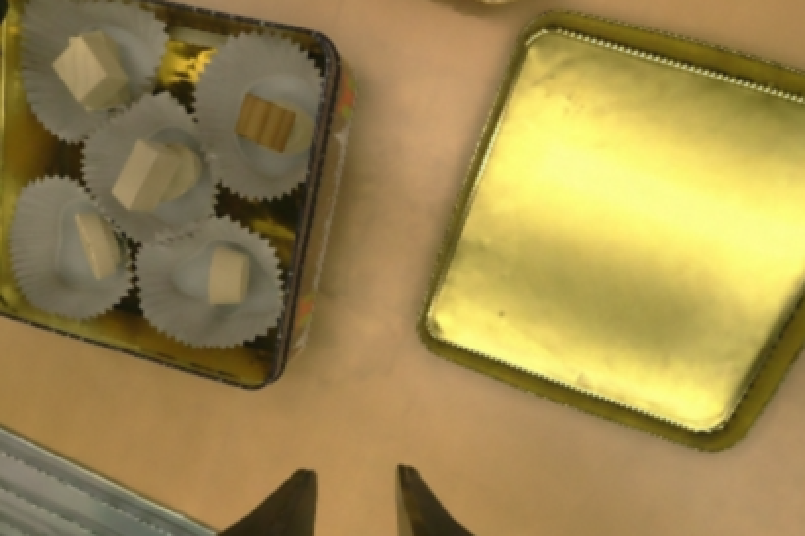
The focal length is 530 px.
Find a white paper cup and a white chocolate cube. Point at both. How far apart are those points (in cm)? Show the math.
White paper cup: pixel (171, 309), depth: about 30.2 cm
White chocolate cube: pixel (91, 59), depth: about 26.3 cm
Difference in the image plane: about 12.7 cm
Depth difference = 30.2 - 26.3 = 3.9 cm
Total distance = sqrt(difference in the image plane^2 + depth difference^2) = sqrt(12.7^2 + 3.9^2) = 13.3 cm
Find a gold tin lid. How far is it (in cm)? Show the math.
Location: (690, 222)
Edge pixels: (602, 418), (731, 49)
Apparent span = sqrt((731 - 602)^2 + (418 - 49)^2) = 391 px
Real span: about 18.4 cm
Distance = focal length * real span / apparent span = 530 * 18.4 / 391 = 24.9 cm
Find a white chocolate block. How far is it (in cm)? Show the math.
Location: (232, 264)
Edge pixels: (226, 304), (232, 251)
Apparent span = sqrt((232 - 226)^2 + (304 - 251)^2) = 53 px
Real span: about 2.9 cm
Distance = focal length * real span / apparent span = 530 * 2.9 / 53 = 29.0 cm
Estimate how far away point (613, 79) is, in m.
0.253
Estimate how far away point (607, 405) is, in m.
0.288
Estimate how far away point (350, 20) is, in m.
0.270
